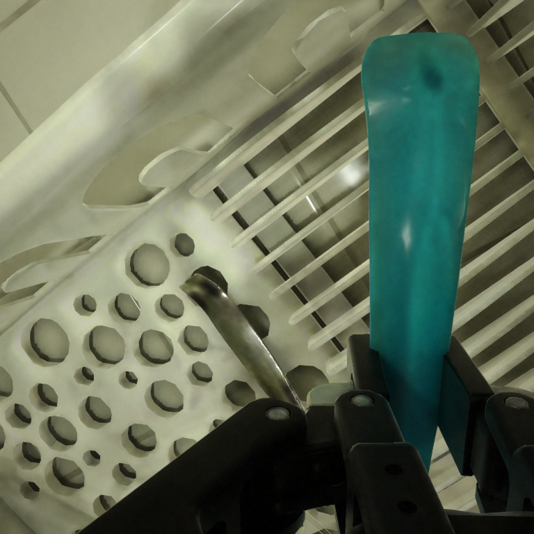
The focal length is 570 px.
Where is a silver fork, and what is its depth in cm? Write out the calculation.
Pixel: (224, 313)
Opposite edges: (235, 354), (258, 335)
Apparent span = sqrt((258 - 235)^2 + (354 - 335)^2) = 30 px
Physical span ≈ 1.6 cm
Distance = focal length * physical span / apparent span = 570 * 1.6 / 30 = 30.4 cm
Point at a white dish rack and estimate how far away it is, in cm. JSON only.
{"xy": [128, 94], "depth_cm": 17.3}
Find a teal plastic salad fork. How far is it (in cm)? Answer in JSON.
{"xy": [408, 112], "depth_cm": 14.1}
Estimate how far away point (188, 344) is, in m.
0.312
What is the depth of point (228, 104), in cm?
21.8
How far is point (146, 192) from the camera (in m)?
0.297
